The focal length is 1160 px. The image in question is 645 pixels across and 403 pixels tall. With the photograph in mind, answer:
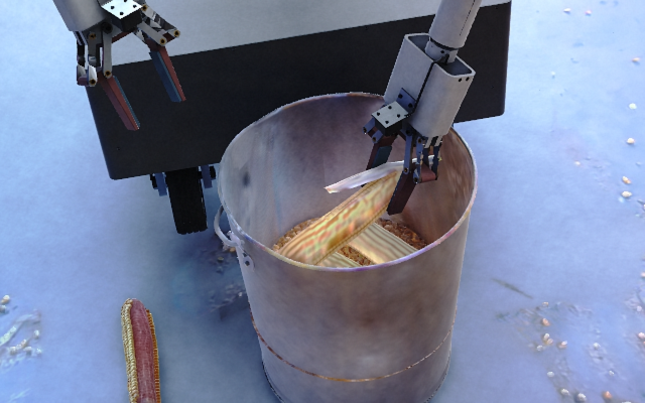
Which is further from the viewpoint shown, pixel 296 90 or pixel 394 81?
pixel 296 90

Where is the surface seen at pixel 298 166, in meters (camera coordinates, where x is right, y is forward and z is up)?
(-0.031, 1.530, 0.046)

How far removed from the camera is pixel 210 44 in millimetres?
1464

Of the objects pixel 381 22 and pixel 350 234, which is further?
pixel 381 22

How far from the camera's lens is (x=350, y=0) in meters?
1.512

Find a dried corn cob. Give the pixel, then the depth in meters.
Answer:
(136, 326), 1.620 meters

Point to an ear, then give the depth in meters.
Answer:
(316,235), 1.333 meters

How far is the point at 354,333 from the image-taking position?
135.0cm

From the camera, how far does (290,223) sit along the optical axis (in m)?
1.585

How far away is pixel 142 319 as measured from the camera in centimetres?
163.1

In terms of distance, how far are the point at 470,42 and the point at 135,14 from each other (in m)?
0.531

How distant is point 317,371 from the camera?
1428 mm

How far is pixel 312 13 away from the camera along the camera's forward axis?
4.912ft

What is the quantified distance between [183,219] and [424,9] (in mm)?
467

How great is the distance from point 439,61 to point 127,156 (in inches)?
19.72

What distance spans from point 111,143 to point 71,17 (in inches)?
15.50

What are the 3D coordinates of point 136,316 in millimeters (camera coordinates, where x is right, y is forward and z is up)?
(-261, 1633, -162)

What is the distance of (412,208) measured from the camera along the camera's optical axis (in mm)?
1555

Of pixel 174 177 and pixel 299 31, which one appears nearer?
pixel 299 31
